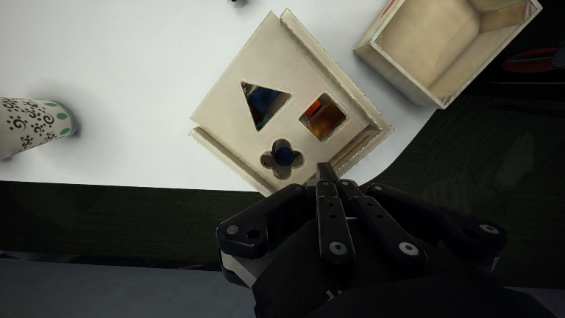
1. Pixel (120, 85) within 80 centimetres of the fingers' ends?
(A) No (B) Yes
B
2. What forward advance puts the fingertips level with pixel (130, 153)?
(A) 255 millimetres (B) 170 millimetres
B
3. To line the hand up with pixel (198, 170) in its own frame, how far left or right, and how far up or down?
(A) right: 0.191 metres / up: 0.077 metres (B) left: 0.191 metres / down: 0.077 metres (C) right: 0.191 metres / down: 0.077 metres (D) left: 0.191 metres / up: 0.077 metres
B
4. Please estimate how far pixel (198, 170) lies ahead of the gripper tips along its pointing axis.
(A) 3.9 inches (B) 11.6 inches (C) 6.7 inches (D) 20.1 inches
C
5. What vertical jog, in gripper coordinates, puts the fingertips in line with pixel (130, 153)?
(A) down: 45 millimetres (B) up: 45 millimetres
A
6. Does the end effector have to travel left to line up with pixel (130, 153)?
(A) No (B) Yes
B
